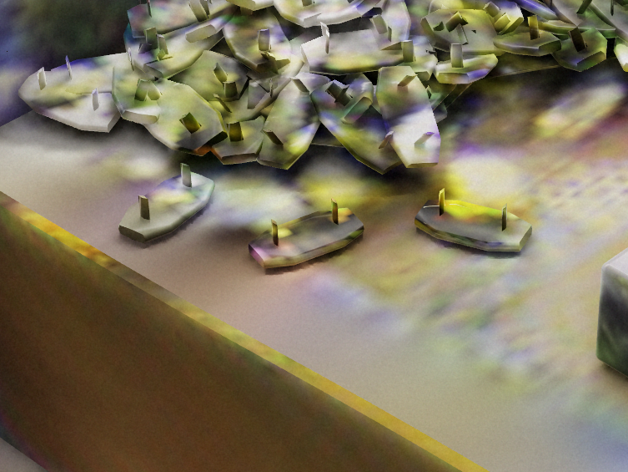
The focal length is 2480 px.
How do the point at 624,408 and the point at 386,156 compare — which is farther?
the point at 386,156

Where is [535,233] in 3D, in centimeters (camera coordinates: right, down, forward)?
(5.1, -0.1, 57.2)

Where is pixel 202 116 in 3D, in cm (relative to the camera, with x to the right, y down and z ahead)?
(-2.7, -2.9, 60.1)

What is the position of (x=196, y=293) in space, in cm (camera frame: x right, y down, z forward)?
(-2.7, 1.3, 56.0)

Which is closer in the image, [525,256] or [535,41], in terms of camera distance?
[525,256]

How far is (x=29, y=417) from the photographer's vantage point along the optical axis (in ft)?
1.683

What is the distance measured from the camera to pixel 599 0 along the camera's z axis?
2.063 feet

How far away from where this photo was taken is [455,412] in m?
0.522

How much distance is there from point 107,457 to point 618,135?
0.563 ft

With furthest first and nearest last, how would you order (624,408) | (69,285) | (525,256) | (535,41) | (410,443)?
(535,41), (525,256), (624,408), (69,285), (410,443)

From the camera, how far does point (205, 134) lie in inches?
23.50

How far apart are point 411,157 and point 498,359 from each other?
0.070 m

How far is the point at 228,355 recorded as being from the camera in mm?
448

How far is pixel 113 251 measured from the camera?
0.574 m

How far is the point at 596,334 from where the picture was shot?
0.541 metres

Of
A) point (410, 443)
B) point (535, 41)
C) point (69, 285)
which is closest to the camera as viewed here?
point (410, 443)

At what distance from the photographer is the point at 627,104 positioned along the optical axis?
0.614 m

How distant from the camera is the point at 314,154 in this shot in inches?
23.74

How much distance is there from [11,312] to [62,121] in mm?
120

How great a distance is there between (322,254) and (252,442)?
118 mm

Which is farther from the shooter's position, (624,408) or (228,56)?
(228,56)

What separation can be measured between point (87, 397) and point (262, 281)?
8.1 centimetres

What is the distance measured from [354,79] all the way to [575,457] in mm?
133
